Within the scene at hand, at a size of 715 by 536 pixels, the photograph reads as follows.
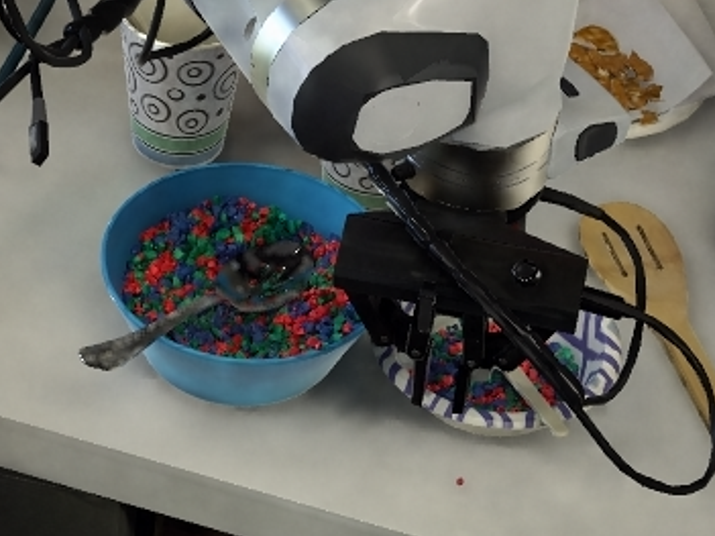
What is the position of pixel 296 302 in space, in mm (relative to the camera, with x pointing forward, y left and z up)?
(2382, 37, -21)

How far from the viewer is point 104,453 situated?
2.328 m

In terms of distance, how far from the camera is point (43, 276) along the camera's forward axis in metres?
2.425

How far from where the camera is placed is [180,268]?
7.808 ft

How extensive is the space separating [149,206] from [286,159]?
0.501 ft

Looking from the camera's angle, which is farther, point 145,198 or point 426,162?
point 145,198

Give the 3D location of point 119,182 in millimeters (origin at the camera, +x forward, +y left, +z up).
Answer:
(2494, 151, 54)

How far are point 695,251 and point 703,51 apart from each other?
17.5 cm

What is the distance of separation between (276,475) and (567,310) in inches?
11.94

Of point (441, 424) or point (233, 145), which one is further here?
point (233, 145)

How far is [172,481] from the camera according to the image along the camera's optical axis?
2.326 meters

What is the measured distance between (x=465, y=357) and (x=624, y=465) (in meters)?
0.192

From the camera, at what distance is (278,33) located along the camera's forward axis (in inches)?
79.57

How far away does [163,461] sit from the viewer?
2.319 metres

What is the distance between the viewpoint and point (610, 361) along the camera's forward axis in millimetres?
2359

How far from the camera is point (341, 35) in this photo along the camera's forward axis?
2.001 m

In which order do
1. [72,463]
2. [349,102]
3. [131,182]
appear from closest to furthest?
[349,102] → [72,463] → [131,182]
